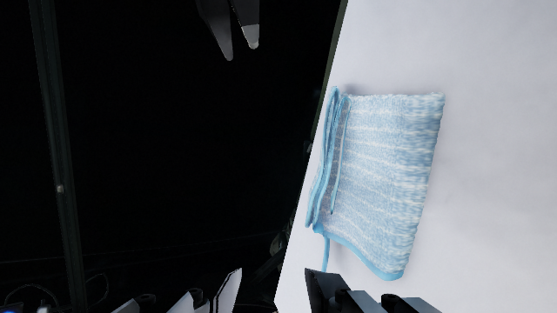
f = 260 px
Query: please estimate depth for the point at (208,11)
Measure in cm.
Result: Roughly 18.1 cm.
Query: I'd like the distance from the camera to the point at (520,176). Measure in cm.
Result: Roughly 14.6 cm.
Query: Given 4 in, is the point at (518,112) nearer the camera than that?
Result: No.
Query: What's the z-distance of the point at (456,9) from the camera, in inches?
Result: Roughly 7.0 in.
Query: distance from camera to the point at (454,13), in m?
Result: Roughly 0.178 m.
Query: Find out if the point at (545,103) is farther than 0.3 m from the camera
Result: No.
